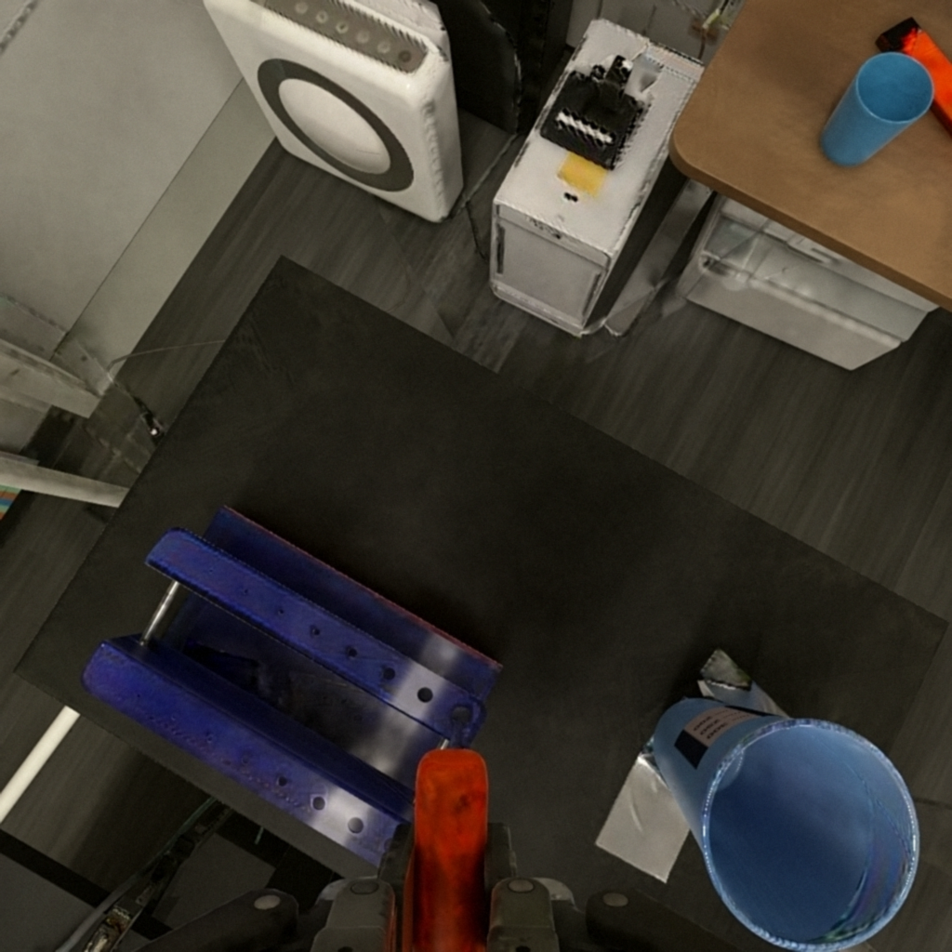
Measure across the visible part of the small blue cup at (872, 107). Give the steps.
Physical size ≈ 7.1 cm
Opposite edges: (851, 81), (895, 136)
Size in pixels = √((895 − 851)² + (136 − 81)²) = 70 px
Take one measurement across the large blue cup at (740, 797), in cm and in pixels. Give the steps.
Physical size ≈ 14.3 cm
Opposite edges: (648, 740), (904, 899)
Size in pixels = √((904 − 648)² + (899 − 740)²) = 301 px
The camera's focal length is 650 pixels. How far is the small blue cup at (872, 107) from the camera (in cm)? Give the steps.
Distance from the camera = focal length × physical size / size in pixels = 650 × 7.1 / 70 = 65.9 cm
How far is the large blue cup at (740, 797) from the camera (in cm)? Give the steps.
Distance from the camera = focal length × physical size / size in pixels = 650 × 14.3 / 301 = 30.9 cm
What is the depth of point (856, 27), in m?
0.746
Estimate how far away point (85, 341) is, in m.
1.434
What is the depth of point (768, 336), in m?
1.447
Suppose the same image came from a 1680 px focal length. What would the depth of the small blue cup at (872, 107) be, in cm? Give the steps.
Distance from the camera = focal length × physical size / size in pixels = 1680 × 7.1 / 70 = 170.4 cm
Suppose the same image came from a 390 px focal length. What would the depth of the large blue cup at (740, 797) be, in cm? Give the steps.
Distance from the camera = focal length × physical size / size in pixels = 390 × 14.3 / 301 = 18.5 cm
